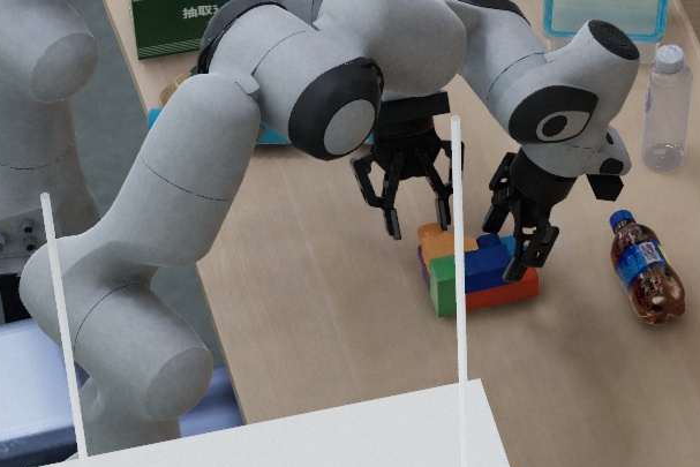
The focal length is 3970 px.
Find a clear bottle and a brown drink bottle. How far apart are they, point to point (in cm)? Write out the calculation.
Clear bottle: pixel (656, 136), depth ≈ 479.9 cm
Brown drink bottle: pixel (646, 265), depth ≈ 467.1 cm
Offset across the image ≈ 16.7 cm
Depth offset = 479.9 − 467.1 = 12.8 cm
Straight-line distance = √(offset across the image² + depth offset²) = √(16.7² + 12.8²) = 21.0 cm
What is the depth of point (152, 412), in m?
4.162
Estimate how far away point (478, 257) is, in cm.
467.2
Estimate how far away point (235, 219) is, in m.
4.798
